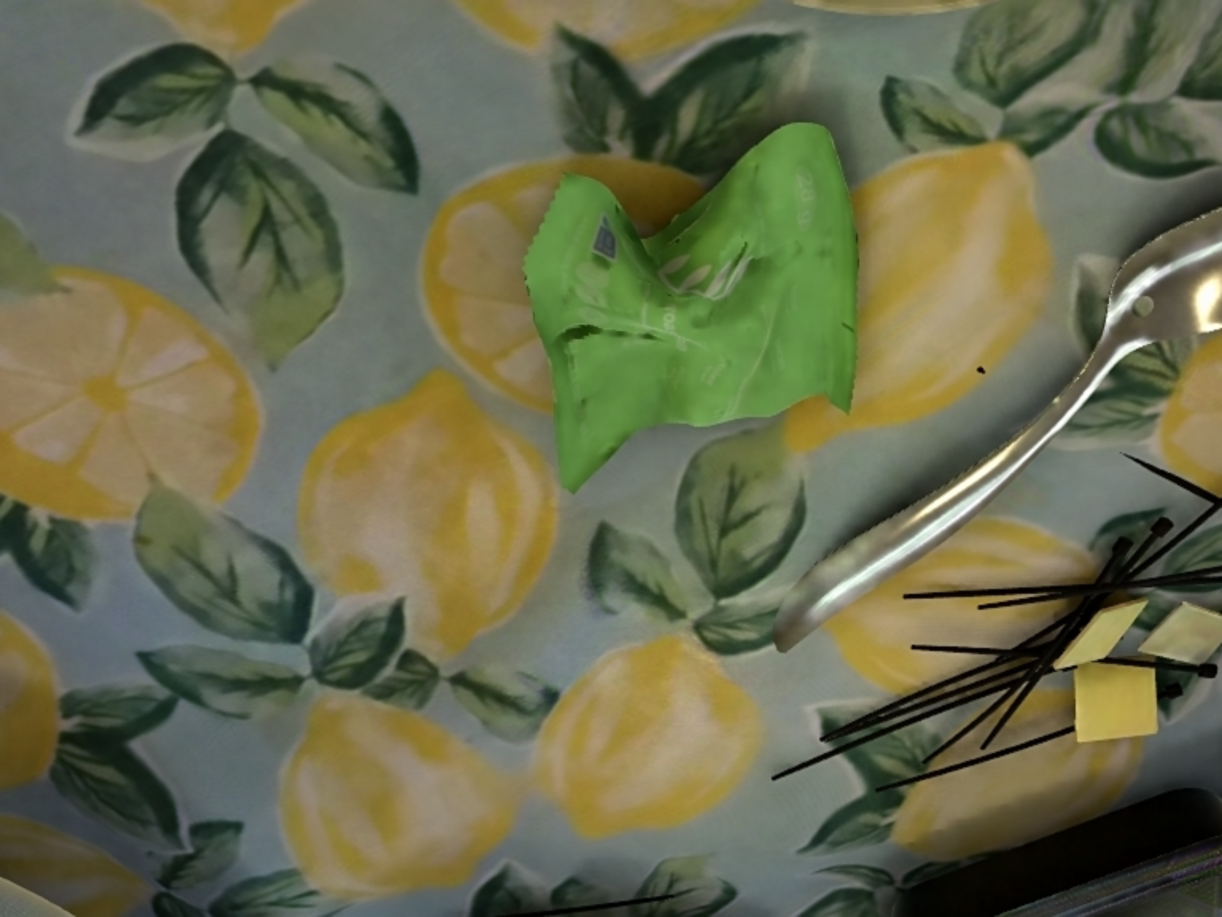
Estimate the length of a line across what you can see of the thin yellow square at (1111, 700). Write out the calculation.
Physical span: about 2.5 cm
Edges: (1074, 702), (1156, 698)
Span in the image = sqrt((1156 - 1074)^2 + (702 - 698)^2) = 82 px
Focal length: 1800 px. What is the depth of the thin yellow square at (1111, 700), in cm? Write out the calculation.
Depth = focal length * physical span / span in the image = 1800 * 2.5 / 82 = 54.9 cm
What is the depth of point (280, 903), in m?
0.534
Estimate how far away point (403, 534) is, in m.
0.474
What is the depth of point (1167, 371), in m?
0.468
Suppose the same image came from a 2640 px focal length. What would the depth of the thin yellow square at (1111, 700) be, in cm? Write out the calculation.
Depth = focal length * physical span / span in the image = 2640 * 2.5 / 82 = 80.5 cm
